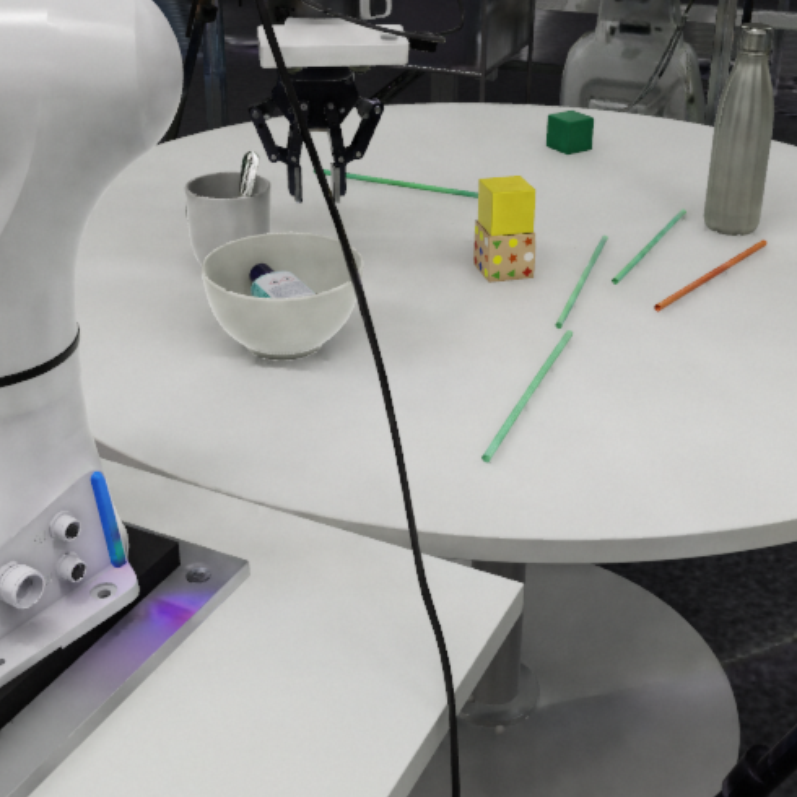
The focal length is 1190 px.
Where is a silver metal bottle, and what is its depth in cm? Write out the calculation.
Location: (734, 155)
Edges: (730, 235), (752, 55)
Size in the image = √((752 − 730)² + (235 − 55)²) = 181 px
Real size ≈ 21.7 cm
Distance from the camera = focal length × real size ÷ size in the image = 1190 × 21.7 ÷ 181 = 142.7 cm
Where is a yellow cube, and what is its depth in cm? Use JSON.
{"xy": [516, 209], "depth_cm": 127.4}
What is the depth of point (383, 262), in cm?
134.2
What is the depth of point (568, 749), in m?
1.642
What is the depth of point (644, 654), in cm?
182.1
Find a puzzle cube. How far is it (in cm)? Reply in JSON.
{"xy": [516, 262], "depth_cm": 130.0}
